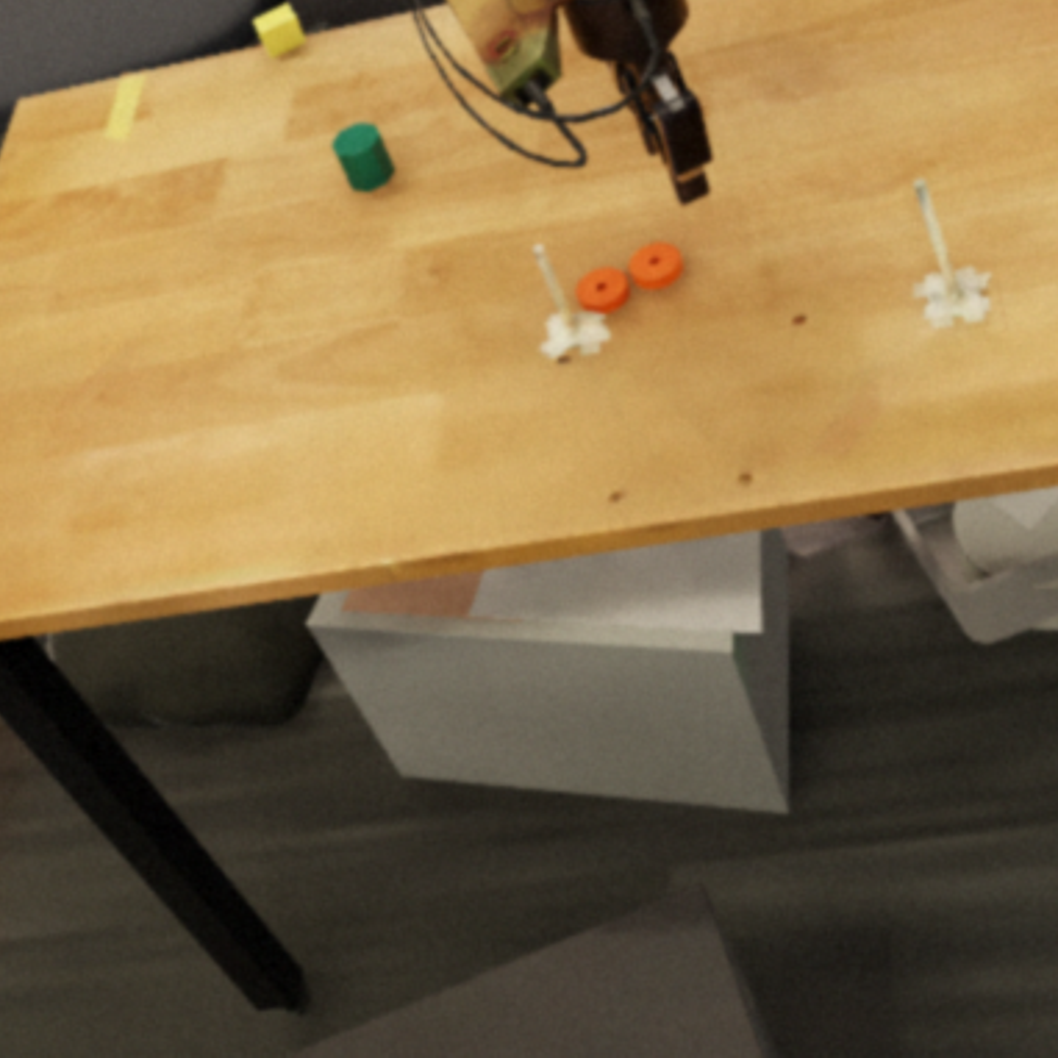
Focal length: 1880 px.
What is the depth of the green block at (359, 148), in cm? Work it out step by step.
True size ≈ 5.2 cm
Endpoints: (349, 127), (378, 188)
Size in the image = sqrt((378 - 349)^2 + (188 - 127)^2) = 68 px
Distance from the camera = focal length * true size / size in the image = 1880 * 5.2 / 68 = 143.8 cm
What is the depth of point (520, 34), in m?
1.107
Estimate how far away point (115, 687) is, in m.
2.052
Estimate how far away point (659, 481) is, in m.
1.176
